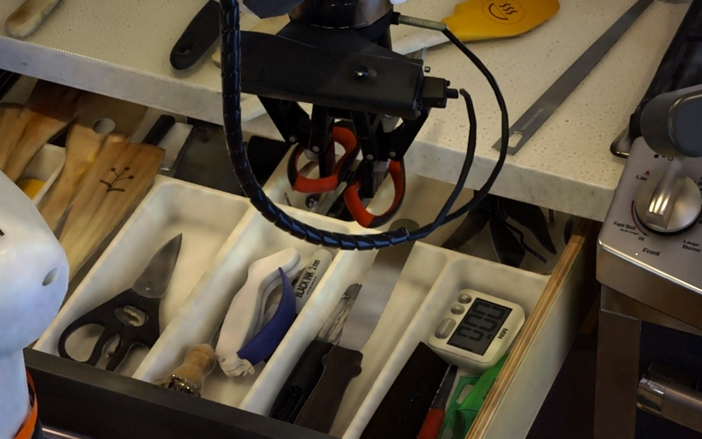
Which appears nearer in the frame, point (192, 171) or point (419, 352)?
point (419, 352)

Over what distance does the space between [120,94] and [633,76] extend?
449 mm

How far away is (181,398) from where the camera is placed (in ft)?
6.620

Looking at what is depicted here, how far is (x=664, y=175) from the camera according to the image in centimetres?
205.4

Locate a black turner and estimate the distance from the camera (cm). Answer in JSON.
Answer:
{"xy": [194, 35], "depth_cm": 225.5}

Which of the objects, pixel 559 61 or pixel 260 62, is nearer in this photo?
pixel 260 62

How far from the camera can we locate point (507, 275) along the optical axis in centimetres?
221.5

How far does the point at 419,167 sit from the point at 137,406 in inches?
13.30

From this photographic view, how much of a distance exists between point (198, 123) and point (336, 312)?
11.27 inches

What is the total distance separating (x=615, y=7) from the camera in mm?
2302

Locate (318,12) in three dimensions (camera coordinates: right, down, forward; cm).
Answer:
(-2.3, -14.5, 182.0)

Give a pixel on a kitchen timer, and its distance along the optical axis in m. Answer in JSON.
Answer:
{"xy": [470, 346], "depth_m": 2.183}

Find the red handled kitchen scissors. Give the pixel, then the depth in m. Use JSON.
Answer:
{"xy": [348, 142], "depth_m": 1.990}

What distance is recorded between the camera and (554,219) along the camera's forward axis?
91.23 inches

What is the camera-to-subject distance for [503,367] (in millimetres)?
2067

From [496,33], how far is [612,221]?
10.18 inches

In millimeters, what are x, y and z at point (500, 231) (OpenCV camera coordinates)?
(131, 10, 2266)

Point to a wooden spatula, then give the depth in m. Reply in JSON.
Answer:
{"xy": [61, 201], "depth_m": 2.301}

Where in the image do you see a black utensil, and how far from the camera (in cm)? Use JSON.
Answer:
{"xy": [503, 247], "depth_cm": 225.3}

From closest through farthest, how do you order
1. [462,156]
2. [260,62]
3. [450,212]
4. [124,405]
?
[260,62], [124,405], [462,156], [450,212]

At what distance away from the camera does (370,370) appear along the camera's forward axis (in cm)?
218.9

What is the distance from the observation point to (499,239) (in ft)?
7.411
